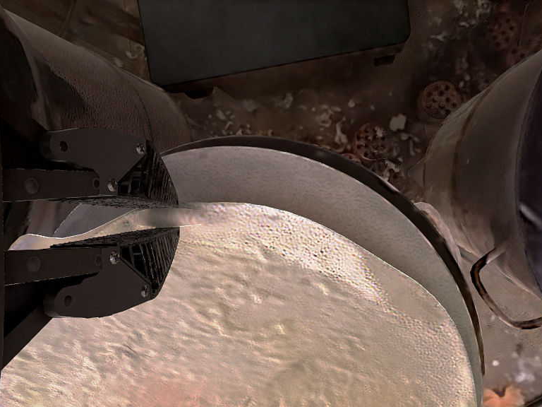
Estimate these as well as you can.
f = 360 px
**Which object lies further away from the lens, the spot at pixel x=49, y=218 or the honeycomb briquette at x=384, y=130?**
the honeycomb briquette at x=384, y=130

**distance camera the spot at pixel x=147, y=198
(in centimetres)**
15.5 cm

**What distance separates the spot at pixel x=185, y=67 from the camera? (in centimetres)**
81.5 cm

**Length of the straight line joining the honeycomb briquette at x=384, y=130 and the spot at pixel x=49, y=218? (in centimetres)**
78.4 cm

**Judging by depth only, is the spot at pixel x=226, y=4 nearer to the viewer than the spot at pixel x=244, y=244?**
nope

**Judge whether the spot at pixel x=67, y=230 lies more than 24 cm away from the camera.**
yep

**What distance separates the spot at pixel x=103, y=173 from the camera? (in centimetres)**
12.8 cm

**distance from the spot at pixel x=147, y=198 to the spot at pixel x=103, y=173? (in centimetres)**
2.9 cm

